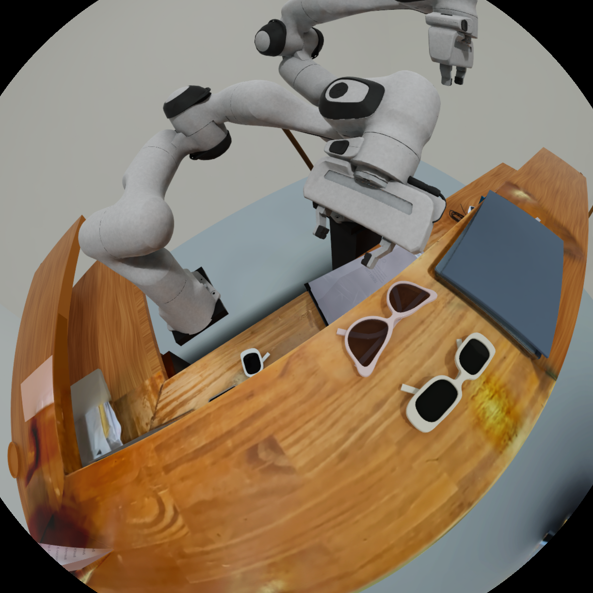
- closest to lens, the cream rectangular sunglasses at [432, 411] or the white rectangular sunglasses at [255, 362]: The cream rectangular sunglasses.
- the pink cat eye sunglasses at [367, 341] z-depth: 11.5 inches.
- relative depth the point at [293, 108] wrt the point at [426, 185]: 5.5 inches.
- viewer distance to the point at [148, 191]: 14.1 inches.
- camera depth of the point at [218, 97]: 15.7 inches.
